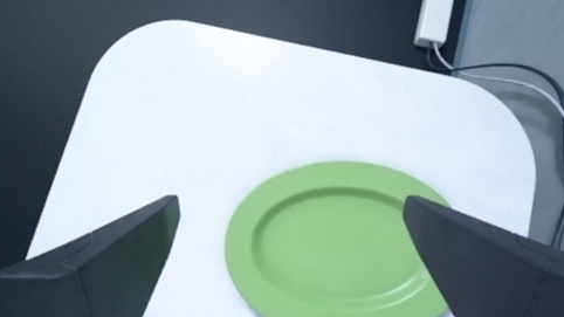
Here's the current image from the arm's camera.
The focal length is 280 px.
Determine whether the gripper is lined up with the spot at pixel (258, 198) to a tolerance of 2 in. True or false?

False.

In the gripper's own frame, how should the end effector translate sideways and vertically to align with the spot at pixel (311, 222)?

Right 1 in; down 4 in.

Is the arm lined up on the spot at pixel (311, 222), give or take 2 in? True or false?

False.

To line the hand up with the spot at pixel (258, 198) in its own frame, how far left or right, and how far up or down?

Left 1 in; down 3 in.

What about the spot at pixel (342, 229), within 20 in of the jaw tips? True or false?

True.

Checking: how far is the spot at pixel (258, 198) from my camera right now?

11 in.

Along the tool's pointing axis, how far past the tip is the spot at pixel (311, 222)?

6 in.

